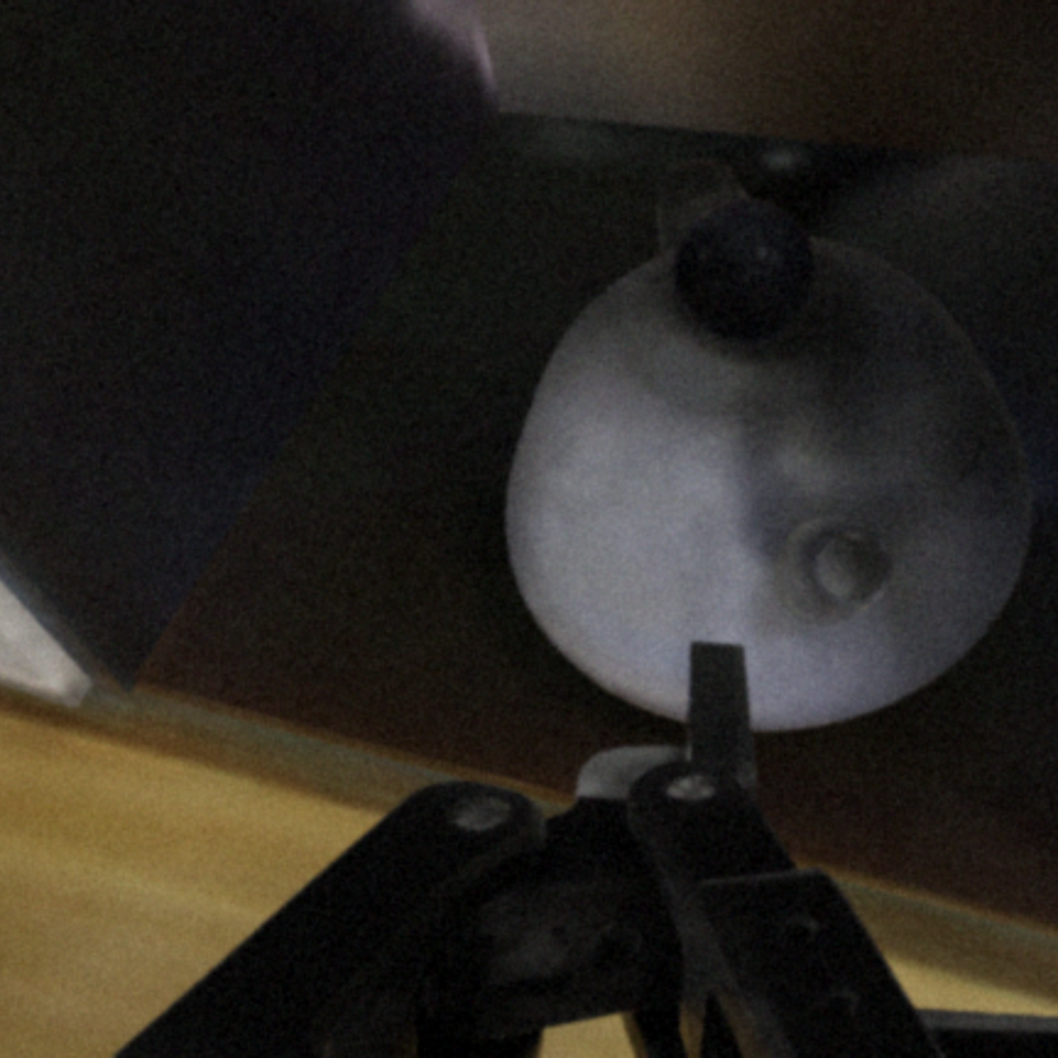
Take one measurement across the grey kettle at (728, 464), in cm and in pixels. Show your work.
True size ~ 11.9 cm
Edges: (551, 358), (991, 622)
Size in pixels = sqrt((991 - 551)**2 + (622 - 358)**2) = 513 px
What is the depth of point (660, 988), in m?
0.121
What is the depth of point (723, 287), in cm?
25.8
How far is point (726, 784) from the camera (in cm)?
12.1
